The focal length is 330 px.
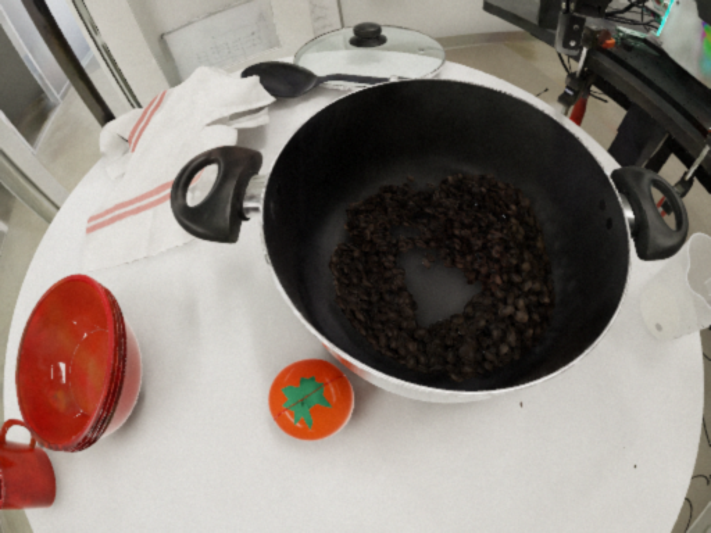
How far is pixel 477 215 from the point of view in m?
0.286

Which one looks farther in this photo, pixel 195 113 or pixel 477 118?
pixel 195 113

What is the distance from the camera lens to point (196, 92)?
1.204ft

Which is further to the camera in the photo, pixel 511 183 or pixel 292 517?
pixel 511 183

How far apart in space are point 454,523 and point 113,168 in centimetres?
59.4

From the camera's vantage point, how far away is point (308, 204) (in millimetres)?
277

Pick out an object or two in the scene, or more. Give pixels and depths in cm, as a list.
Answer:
- black ladle (282, 85): 42.2 cm
- black cooking pot (331, 149): 26.6 cm
- white towel (122, 225): 33.0 cm
- red bowl (121, 403): 19.7 cm

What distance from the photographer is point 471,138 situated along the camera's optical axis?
0.937 feet

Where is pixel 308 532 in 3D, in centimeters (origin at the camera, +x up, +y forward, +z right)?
(-19.8, 18.7, -3.5)

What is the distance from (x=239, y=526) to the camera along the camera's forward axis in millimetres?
189

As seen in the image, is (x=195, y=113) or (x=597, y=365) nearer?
(x=597, y=365)

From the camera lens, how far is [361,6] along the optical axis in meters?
1.385

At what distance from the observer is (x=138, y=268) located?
1.009ft

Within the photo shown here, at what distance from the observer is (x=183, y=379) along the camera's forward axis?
24.9 cm

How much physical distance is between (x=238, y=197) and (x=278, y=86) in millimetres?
311

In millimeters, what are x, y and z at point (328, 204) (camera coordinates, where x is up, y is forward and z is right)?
(57, 298, -25)

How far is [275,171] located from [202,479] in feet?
0.815

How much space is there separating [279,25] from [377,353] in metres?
1.582
